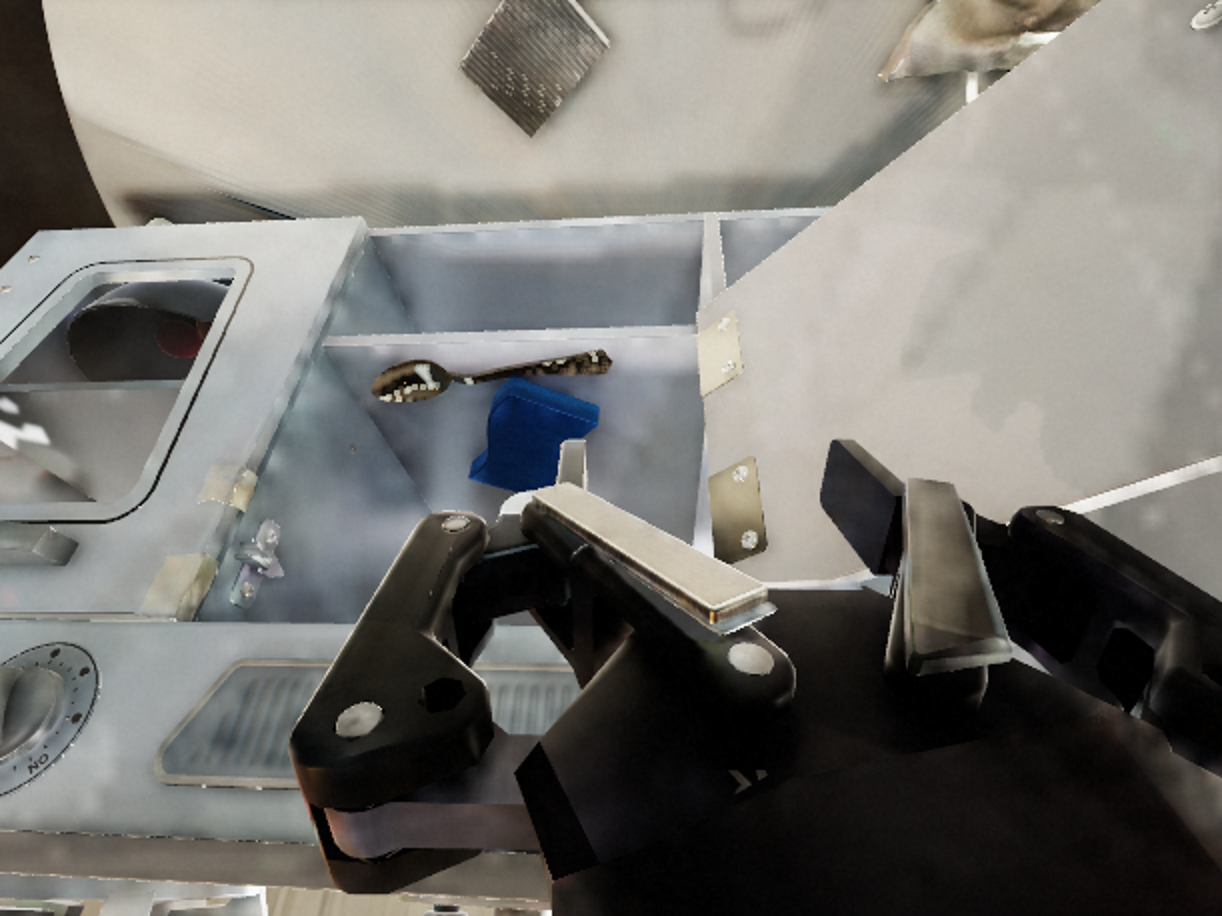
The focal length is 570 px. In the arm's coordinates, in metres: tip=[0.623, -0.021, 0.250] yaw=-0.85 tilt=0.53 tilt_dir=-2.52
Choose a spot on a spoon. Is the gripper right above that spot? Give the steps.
Spoon: at (389, 385)
Spot straight below the gripper: (674, 24)
Offset right in the picture: about -0.171 m
Offset up in the picture: about -0.132 m
Picture right, in the arm's axes = (cos(yaw), sin(yaw)) = (cos(-0.85), sin(-0.85)) = (0.660, -0.751)
Picture up, in the arm's axes = (-sin(yaw), cos(yaw)) = (0.751, 0.660)
Move = offset right * picture right + offset up * picture up = -0.171 * (0.660, -0.751) + (-0.132) * (0.751, 0.660) = (-0.212, 0.041) m
New position = tip + move = (0.623, -0.021) + (-0.212, 0.041) = (0.411, 0.020) m
Distance to move = sqrt((-0.212)^2 + 0.041^2) = 0.216 m
Lined up (within 0.02 m)? 0.216 >= 0.02, so no
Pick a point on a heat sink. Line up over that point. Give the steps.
Heat sink: at (561, 45)
Spot straight below the gripper: (674, 24)
Offset right in the picture: about -0.071 m
Offset up in the picture: about -0.010 m
Picture right, in the arm's axes = (cos(yaw), sin(yaw)) = (cos(-0.85), sin(-0.85)) = (0.660, -0.751)
Picture up, in the arm's axes = (-sin(yaw), cos(yaw)) = (0.751, 0.660)
Move = offset right * picture right + offset up * picture up = -0.071 * (0.660, -0.751) + (-0.010) * (0.751, 0.660) = (-0.054, 0.047) m
New position = tip + move = (0.623, -0.021) + (-0.054, 0.047) = (0.569, 0.026) m
Distance to move = sqrt((-0.054)^2 + 0.047^2) = 0.072 m
Lined up to begin with (within 0.02 m)? 0.072 >= 0.02, so no
